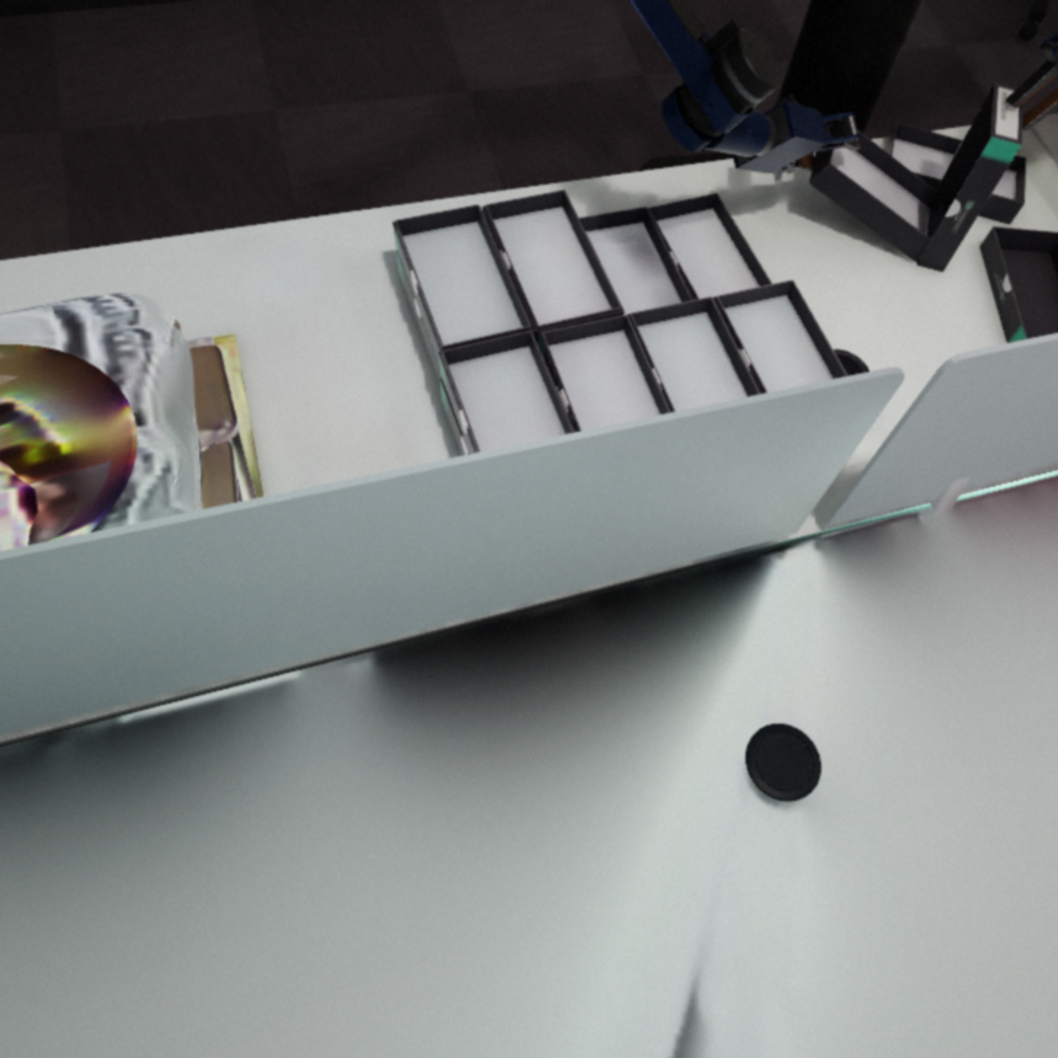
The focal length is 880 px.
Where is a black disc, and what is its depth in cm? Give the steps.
Position in the image: (781, 762)
Edge pixels: (783, 723), (783, 800)
Size in the image = 800 - 723 = 77 px
Actual size ~ 7.5 cm
Depth = focal length * actual size / size in the image = 880 * 7.5 / 77 = 85.7 cm
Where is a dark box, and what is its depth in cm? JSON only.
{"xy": [978, 172], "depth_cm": 105.9}
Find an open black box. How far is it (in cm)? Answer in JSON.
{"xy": [688, 333], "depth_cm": 101.5}
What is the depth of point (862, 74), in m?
1.346
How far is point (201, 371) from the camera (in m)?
0.907
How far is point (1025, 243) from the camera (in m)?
1.216
